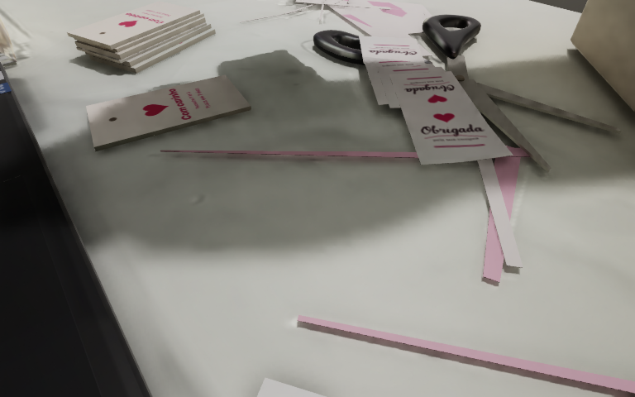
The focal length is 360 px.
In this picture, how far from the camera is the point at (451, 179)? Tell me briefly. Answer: Estimated at 17.8 centimetres.
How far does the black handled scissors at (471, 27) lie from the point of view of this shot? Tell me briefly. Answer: Roughly 29.3 centimetres.
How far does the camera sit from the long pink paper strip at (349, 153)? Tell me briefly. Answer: Roughly 18.8 centimetres from the viewpoint.
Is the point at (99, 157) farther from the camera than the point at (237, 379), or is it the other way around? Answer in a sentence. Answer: The point at (99, 157) is farther.
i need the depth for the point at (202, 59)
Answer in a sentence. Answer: The point at (202, 59) sits about 27.7 centimetres away.
